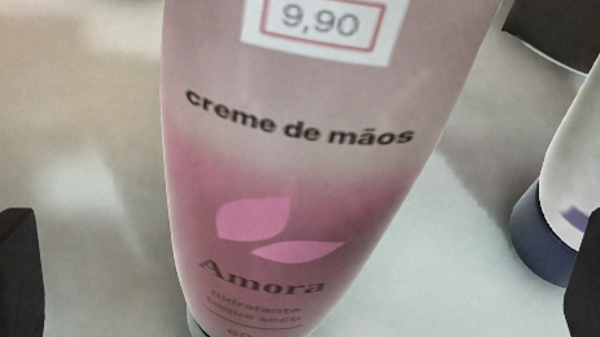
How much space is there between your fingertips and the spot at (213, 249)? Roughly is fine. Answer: About 6 centimetres from the spot at (213, 249).
